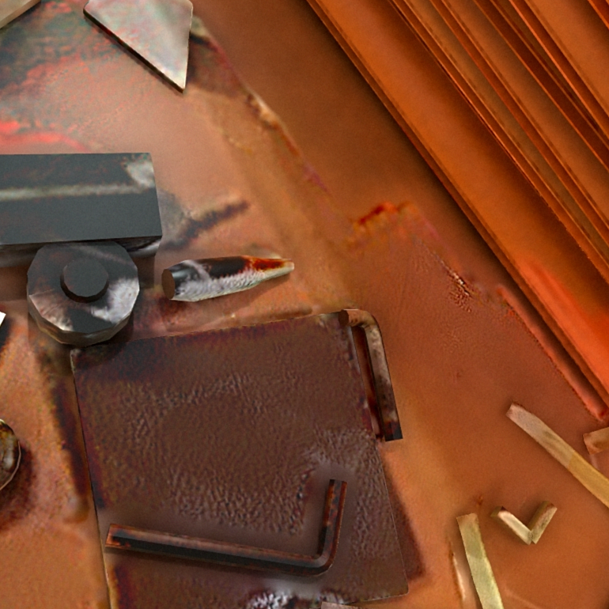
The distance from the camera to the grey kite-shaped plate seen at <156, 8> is 24.4 cm.
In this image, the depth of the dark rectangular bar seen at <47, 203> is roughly 19.5 cm.
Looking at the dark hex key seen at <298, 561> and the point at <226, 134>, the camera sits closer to the dark hex key seen at <298, 561>.
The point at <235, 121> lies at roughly 24.7 cm from the camera.
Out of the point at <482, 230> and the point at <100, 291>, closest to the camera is the point at <100, 291>.
